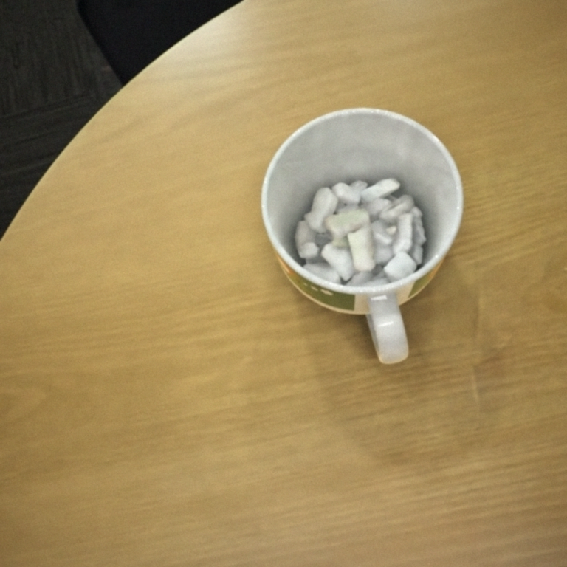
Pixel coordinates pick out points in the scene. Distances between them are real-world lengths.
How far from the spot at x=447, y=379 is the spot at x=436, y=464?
around 56 mm

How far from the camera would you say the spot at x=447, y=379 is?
around 427 mm

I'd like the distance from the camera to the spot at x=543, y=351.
around 427 mm

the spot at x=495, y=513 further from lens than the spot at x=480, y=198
no

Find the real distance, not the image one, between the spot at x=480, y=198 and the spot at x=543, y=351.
around 117 mm

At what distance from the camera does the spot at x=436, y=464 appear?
around 412 mm

